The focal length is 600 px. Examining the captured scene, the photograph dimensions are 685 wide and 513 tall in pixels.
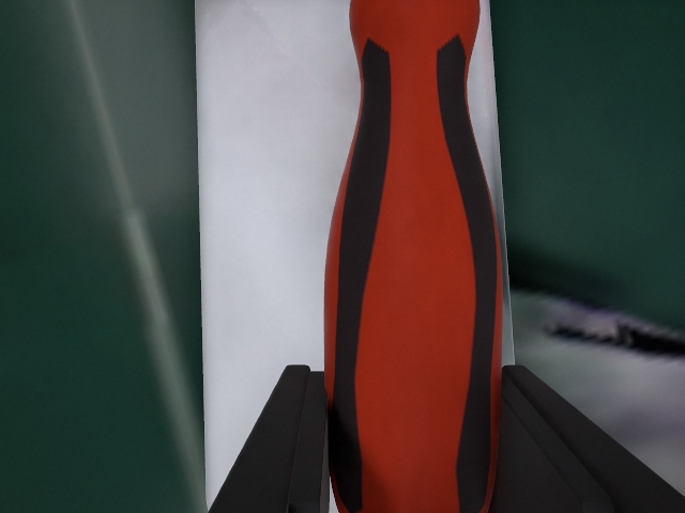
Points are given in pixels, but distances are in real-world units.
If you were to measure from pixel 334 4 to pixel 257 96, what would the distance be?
0.094 ft

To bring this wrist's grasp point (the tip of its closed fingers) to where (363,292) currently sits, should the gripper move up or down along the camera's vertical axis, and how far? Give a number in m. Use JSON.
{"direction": "up", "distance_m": 0.025}

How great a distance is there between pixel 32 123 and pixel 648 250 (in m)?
0.172

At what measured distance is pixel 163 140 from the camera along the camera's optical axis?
16.4 cm

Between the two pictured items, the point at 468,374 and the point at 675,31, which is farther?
the point at 675,31

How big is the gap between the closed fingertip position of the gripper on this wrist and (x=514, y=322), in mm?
77

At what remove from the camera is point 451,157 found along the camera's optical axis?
0.260ft

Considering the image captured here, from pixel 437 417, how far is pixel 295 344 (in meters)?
0.071

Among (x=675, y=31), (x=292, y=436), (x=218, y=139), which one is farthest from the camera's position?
(x=675, y=31)

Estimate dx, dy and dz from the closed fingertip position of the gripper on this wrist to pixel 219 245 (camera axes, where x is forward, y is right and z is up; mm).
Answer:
(46, -40, 32)

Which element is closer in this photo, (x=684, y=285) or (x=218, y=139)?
(x=218, y=139)

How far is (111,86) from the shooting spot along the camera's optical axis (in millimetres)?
163

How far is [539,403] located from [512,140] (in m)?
0.101

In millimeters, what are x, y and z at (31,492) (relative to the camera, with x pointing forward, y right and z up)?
(166, -86, -65)

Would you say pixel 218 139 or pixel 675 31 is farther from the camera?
pixel 675 31

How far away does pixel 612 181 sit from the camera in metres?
0.164

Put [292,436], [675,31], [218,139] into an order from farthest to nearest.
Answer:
[675,31] → [218,139] → [292,436]

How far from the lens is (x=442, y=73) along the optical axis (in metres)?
0.081

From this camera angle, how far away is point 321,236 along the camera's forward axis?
0.144 meters

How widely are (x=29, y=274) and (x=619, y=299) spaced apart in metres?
0.162

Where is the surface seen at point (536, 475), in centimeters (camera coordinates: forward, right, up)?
(7.0, 2.3, -2.5)

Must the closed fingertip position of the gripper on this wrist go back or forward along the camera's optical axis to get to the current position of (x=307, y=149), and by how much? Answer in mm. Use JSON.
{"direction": "forward", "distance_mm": 45}

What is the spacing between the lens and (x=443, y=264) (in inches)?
3.01

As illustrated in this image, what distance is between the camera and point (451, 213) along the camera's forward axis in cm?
7.7

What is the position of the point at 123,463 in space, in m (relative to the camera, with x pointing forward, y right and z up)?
(0.165, -0.061, -0.057)

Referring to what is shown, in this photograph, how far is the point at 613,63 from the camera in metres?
0.164

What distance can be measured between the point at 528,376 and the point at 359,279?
0.032 m
